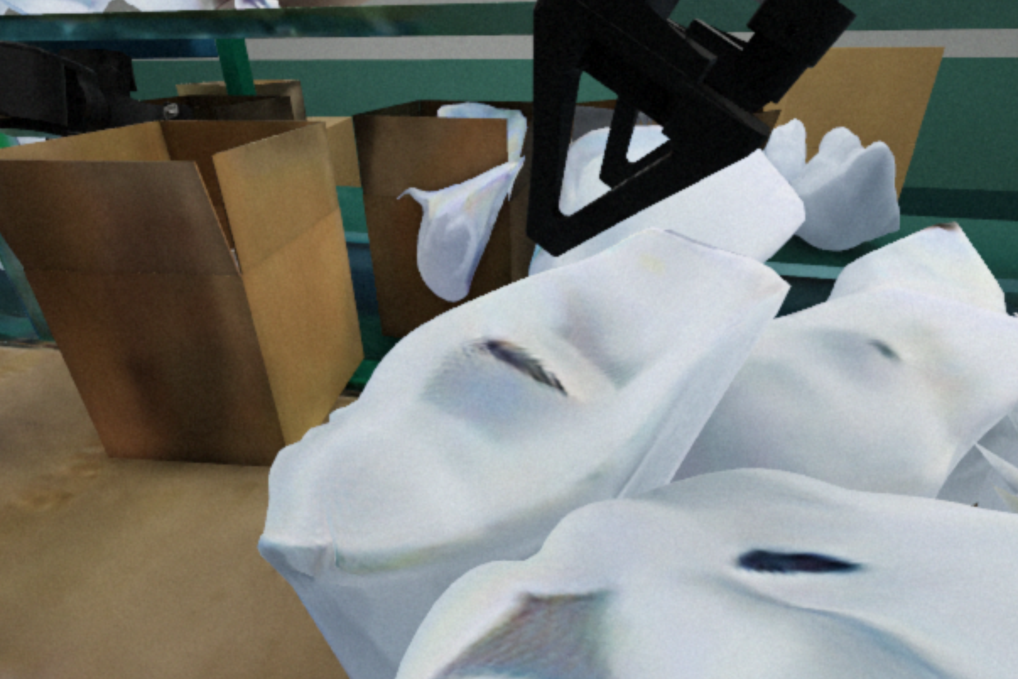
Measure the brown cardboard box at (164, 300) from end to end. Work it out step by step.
True size ≈ 32.4 cm
Opposite edges: (134, 125), (192, 462)
Apparent size = √((192 - 134)² + (462 - 125)²) = 342 px
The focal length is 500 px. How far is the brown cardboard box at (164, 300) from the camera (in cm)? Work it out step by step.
Depth = focal length · true size / apparent size = 500 · 32.4 / 342 = 47.4 cm
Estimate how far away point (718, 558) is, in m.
0.163
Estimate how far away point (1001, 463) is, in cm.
22.1
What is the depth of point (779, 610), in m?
0.133
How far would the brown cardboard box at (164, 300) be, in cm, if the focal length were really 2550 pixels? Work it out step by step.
Depth = focal length · true size / apparent size = 2550 · 32.4 / 342 = 241.6 cm
